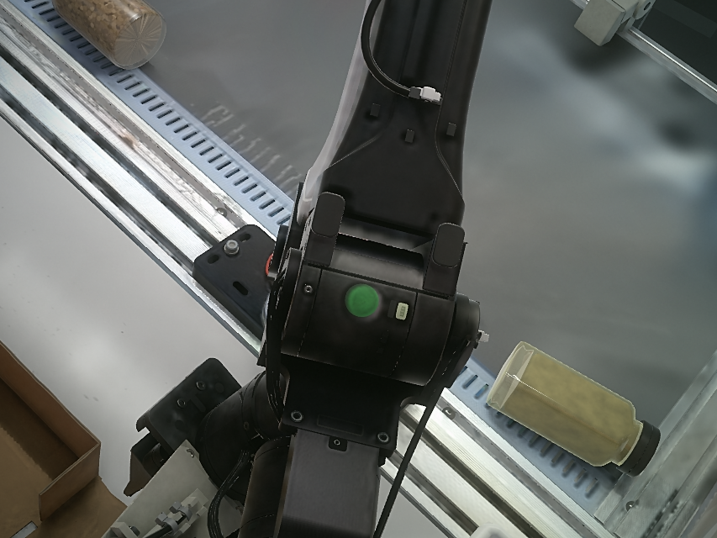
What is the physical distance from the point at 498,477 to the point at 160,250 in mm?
319

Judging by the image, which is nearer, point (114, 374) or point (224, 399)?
point (224, 399)

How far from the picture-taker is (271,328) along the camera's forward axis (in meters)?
0.405

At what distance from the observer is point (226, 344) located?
72.7 centimetres

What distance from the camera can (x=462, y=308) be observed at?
414mm

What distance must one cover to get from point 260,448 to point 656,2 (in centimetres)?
115.7

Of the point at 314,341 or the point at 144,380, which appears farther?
the point at 144,380

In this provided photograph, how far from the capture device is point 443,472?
70.0 centimetres

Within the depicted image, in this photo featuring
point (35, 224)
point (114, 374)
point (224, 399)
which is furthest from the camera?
point (35, 224)

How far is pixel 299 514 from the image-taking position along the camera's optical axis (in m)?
0.384

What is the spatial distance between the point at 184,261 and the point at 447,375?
40.7 cm

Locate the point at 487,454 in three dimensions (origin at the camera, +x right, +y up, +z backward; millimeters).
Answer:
(97, -140, -715)

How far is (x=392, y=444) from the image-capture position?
1.370 ft

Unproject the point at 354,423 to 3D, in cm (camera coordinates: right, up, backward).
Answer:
(-0.2, -6.8, -41.9)

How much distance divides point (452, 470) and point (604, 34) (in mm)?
612

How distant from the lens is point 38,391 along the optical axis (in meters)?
0.626

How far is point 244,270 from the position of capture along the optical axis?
0.756 metres

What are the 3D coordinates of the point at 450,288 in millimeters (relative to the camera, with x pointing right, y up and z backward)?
(39, -8, -400)

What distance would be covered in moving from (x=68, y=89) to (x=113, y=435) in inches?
13.42

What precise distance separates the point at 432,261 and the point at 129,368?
363 millimetres

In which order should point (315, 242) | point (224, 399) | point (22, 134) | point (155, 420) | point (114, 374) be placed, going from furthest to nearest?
point (22, 134)
point (114, 374)
point (224, 399)
point (155, 420)
point (315, 242)

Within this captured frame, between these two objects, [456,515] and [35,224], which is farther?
[35,224]

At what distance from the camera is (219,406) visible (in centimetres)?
50.9
